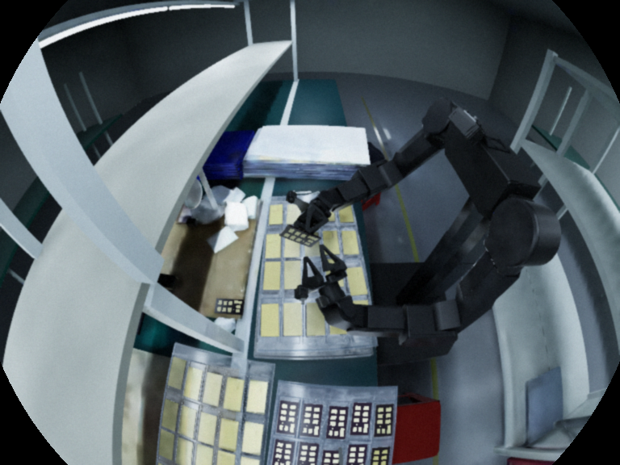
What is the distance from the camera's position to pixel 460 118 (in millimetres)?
346

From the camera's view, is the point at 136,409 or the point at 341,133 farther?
the point at 341,133

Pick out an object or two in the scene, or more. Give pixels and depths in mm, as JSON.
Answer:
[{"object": "grey post", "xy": [187, 317], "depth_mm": 357}, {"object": "clear plastic tray", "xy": [335, 345], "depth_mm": 596}]

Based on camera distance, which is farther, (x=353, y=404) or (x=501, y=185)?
(x=353, y=404)

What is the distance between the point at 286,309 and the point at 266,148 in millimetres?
790

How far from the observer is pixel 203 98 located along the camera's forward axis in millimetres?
683

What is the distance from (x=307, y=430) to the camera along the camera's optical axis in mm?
469

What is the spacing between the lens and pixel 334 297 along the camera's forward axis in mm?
554

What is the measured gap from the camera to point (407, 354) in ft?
3.380

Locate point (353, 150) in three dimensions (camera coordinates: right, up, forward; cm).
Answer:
(21.7, 40.4, 107.9)

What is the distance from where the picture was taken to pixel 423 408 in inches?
27.33

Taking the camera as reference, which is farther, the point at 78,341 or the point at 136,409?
the point at 136,409

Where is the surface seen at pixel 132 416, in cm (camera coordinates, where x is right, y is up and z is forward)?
(-60.2, -62.7, 43.7)

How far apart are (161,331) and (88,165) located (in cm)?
73.5

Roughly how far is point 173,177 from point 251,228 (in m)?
0.528

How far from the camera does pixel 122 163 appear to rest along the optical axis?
458 mm

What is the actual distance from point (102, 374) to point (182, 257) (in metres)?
0.708

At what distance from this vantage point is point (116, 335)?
0.688 ft
